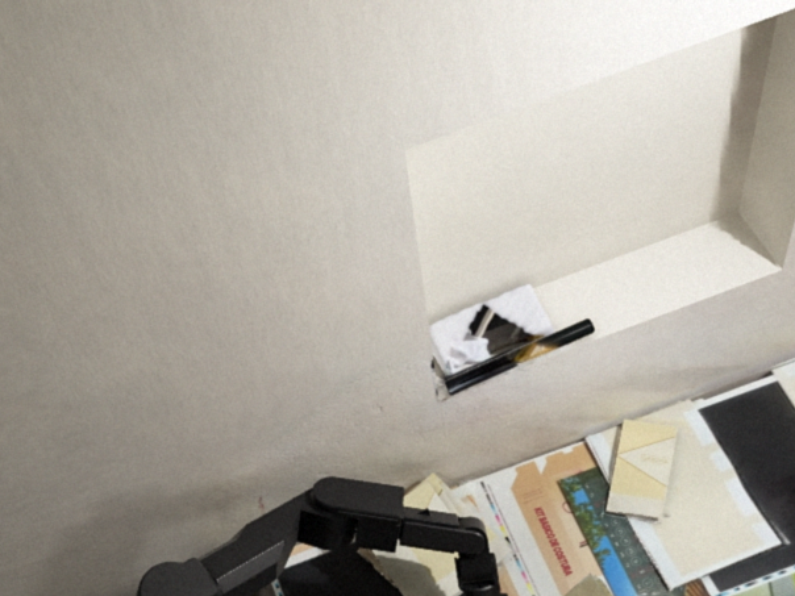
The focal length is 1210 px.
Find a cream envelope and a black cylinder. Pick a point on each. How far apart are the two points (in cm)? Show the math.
Cream envelope: at (628, 486), depth ≈ 244.2 cm
Black cylinder: at (556, 344), depth ≈ 225.3 cm
Offset in the image plane ≈ 33.8 cm
Depth offset = 244.2 − 225.3 = 18.9 cm
Total distance = √(offset in the image plane² + depth offset²) = √(33.8² + 18.9²) = 38.7 cm
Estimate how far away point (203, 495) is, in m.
2.270
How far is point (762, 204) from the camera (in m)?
2.269
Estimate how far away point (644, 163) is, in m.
2.171
